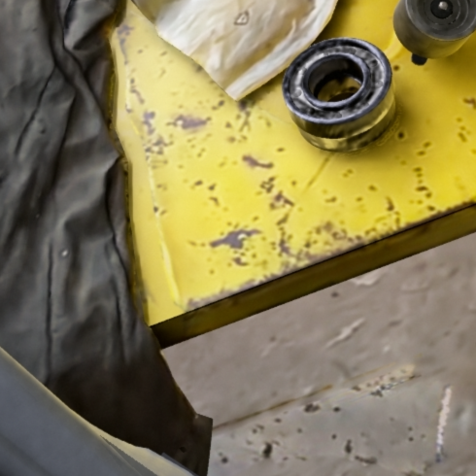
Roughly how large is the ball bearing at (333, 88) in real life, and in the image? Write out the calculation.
Physical span ≈ 5.3 cm
Edges: (284, 101), (392, 74)
Span in pixels = √((392 - 284)² + (101 - 74)²) = 111 px
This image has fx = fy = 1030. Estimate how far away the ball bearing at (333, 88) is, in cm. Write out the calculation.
Distance from the camera = focal length · physical span / span in pixels = 1030 · 5.3 / 111 = 49.2 cm
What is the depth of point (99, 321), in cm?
49.5
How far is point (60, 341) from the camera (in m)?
0.494
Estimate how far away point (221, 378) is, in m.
1.035
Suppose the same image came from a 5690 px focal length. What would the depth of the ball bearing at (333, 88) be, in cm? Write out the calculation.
Distance from the camera = focal length · physical span / span in pixels = 5690 · 5.3 / 111 = 271.7 cm
